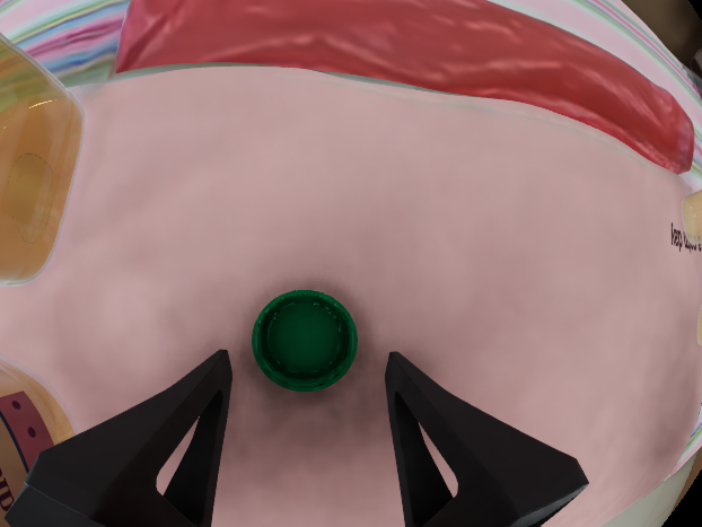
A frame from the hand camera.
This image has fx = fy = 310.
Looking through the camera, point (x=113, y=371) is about 10.6 cm away.
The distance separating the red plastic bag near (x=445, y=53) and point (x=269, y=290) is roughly 15.6 cm.
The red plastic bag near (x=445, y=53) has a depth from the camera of 13.7 cm.
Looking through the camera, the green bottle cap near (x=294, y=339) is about 12.0 cm away.
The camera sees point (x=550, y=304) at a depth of 14.5 cm.
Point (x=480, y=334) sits 13.6 cm from the camera.
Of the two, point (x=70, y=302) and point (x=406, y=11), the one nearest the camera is point (x=70, y=302).
